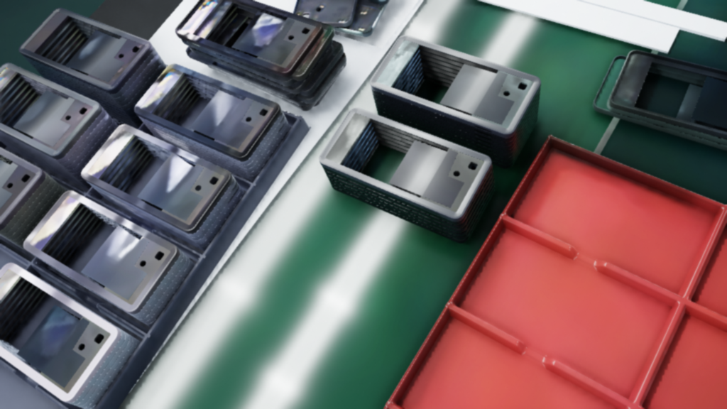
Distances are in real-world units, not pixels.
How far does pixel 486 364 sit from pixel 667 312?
16.6 cm

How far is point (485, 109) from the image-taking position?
0.637 meters

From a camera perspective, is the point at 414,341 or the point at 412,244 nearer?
the point at 414,341

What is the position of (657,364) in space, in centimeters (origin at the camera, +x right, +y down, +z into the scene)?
(24.8, 13.5, 53.7)

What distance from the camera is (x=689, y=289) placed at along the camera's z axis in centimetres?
56.0

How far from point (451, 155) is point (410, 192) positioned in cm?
5.5

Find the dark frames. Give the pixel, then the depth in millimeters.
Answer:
[634,64], 681 millimeters

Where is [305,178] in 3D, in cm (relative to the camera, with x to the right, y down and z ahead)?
(-6.5, -2.9, 71.5)

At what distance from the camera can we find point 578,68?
719mm

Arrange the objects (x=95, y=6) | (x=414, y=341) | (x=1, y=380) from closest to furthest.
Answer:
(x=414, y=341) < (x=1, y=380) < (x=95, y=6)

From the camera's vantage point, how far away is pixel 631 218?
2.009 feet

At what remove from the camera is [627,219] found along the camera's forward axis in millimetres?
612

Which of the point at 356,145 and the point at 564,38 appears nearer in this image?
the point at 356,145

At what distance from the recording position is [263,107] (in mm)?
695

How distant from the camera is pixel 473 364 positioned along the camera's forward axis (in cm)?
57.4

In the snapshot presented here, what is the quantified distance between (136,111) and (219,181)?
0.497 ft

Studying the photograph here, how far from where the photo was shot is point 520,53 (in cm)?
74.4

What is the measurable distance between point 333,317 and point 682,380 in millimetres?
315
